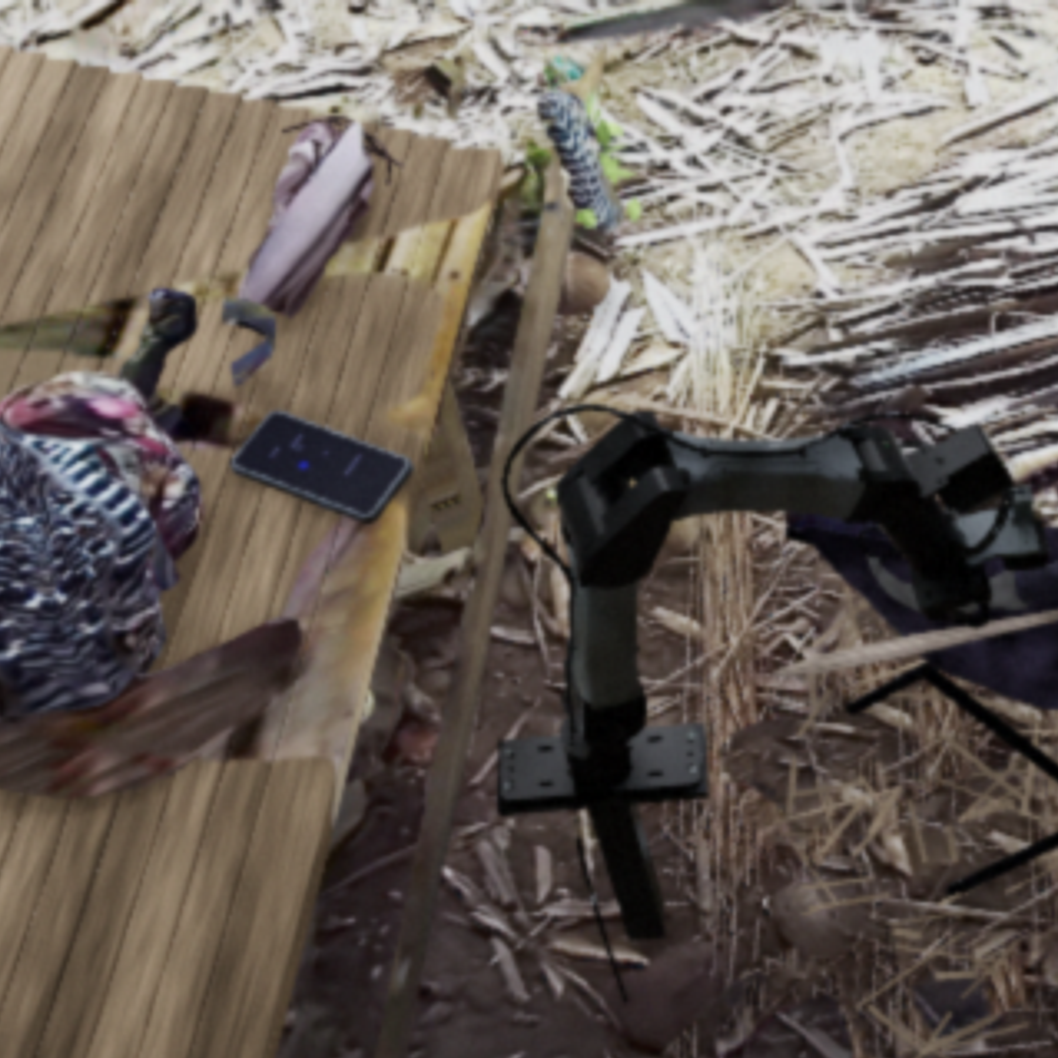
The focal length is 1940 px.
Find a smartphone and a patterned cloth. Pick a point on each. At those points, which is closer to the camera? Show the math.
Smartphone: at (286, 446), depth ~ 188.2 cm
Patterned cloth: at (38, 575), depth ~ 167.4 cm
Comparison: 167.4 < 188.2
Closer to the camera: patterned cloth
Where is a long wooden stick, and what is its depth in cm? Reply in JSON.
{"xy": [867, 651], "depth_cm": 195.7}
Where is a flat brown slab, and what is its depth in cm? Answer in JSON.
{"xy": [67, 751], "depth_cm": 169.7}
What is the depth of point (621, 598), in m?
1.69
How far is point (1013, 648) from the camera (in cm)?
201.4
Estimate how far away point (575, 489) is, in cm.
163.1
